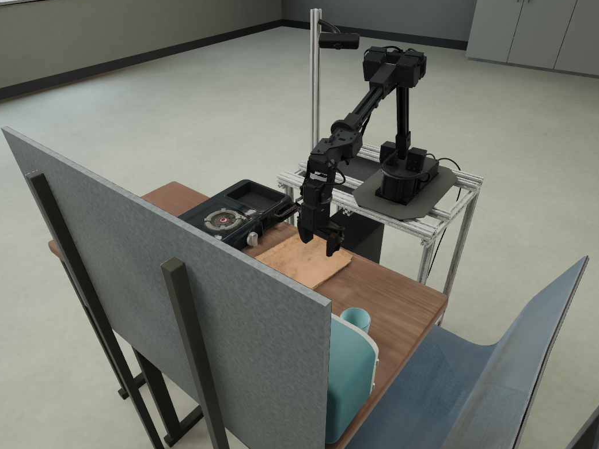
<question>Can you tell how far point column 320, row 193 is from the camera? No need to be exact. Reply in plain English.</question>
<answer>About 67 cm from the camera.</answer>
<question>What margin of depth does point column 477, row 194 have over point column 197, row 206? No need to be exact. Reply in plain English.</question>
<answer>Just about 17 cm.</answer>
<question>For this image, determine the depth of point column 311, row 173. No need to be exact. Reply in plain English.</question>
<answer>The camera is 68 cm from point column 311, row 173.</answer>
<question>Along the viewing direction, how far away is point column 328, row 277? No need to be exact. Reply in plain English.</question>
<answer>Point column 328, row 277 sits about 85 cm away.</answer>
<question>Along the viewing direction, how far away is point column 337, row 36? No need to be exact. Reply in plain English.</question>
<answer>About 96 cm.</answer>
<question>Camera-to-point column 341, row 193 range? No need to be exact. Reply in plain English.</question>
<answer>Close to 112 cm.</answer>
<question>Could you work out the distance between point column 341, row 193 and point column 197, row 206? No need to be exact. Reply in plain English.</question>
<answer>They're about 38 cm apart.</answer>
